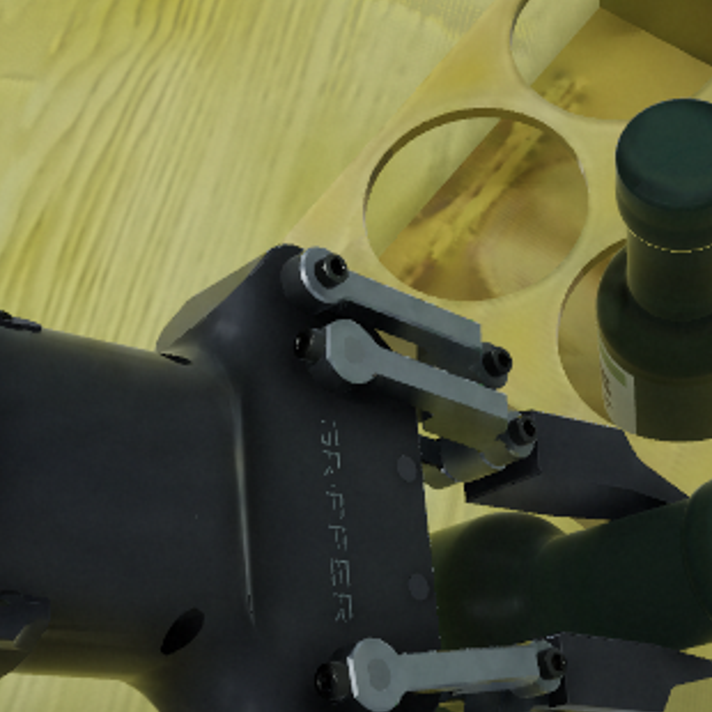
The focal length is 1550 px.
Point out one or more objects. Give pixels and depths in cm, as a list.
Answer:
- dark green oil bottle (706,306): 40.7 cm

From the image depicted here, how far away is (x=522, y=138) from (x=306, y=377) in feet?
1.039

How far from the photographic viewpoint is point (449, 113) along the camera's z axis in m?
0.490

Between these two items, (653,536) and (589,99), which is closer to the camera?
(653,536)

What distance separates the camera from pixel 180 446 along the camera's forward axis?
212 millimetres

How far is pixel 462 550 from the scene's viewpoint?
32.5cm

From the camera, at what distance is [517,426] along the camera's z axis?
0.277 meters

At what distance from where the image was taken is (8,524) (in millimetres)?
194

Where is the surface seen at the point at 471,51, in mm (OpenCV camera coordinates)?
(37, -98, 498)

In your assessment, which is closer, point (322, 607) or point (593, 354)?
point (322, 607)

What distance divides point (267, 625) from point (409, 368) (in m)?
0.052

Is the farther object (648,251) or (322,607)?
(648,251)

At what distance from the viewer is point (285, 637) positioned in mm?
229

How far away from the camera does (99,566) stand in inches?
7.99

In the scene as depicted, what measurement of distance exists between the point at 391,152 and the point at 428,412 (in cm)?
23.4

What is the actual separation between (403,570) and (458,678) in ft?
0.064

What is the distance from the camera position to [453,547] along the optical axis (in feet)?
1.075

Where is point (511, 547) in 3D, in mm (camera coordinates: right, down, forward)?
(32, 40, 324)
